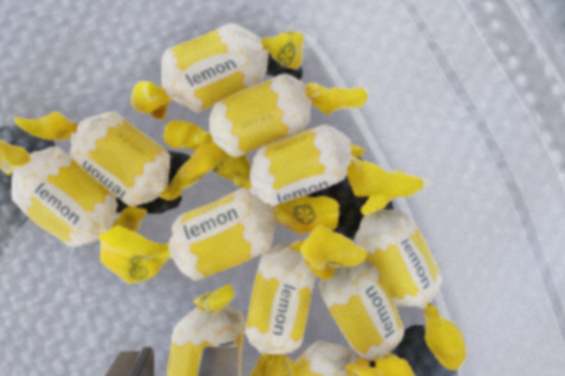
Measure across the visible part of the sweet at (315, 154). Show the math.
Actual size ≈ 1.6 cm
Opposite edges: (314, 127), (318, 190)
Size in pixels = sqrt((318 - 314)^2 + (190 - 127)^2) = 63 px
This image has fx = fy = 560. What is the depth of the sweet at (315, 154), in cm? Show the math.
Depth = focal length * actual size / size in pixels = 560 * 1.6 / 63 = 14.2 cm
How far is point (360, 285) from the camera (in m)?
0.14
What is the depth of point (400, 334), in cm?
13.7
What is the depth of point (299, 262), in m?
0.14
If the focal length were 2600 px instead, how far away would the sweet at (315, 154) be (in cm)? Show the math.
Depth = focal length * actual size / size in pixels = 2600 * 1.6 / 63 = 66.0 cm
